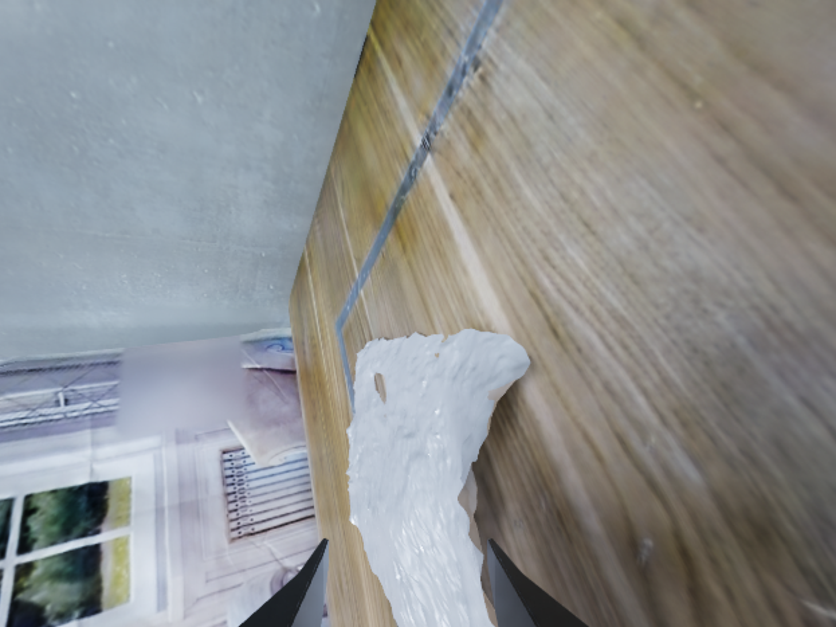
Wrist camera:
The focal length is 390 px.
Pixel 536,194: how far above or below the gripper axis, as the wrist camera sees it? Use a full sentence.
According to the wrist camera, pixel 536,194 sits relative to the claw's center line at 17.7 centimeters up.
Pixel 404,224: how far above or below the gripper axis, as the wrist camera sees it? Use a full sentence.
According to the wrist camera, pixel 404,224 sits relative to the claw's center line at 20.1 centimeters up.
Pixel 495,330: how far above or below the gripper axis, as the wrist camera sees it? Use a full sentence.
According to the wrist camera, pixel 495,330 sits relative to the claw's center line at 10.3 centimeters up.
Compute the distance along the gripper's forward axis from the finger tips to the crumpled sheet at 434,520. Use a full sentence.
The remaining forward travel before the fingers are even with the crumpled sheet at 434,520 is 10.9 centimeters.
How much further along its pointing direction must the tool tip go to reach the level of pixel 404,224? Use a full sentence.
The approach-axis offset between the TCP and pixel 404,224 is 16.4 centimeters.
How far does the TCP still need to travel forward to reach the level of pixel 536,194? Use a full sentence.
Counting only the direction the gripper points, pixel 536,194 is ahead of the jaw tips by 2.7 centimeters.
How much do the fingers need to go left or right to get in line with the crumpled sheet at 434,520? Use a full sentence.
Lining my fingers up with the crumpled sheet at 434,520 takes a sideways move of 2.3 centimeters to the right.
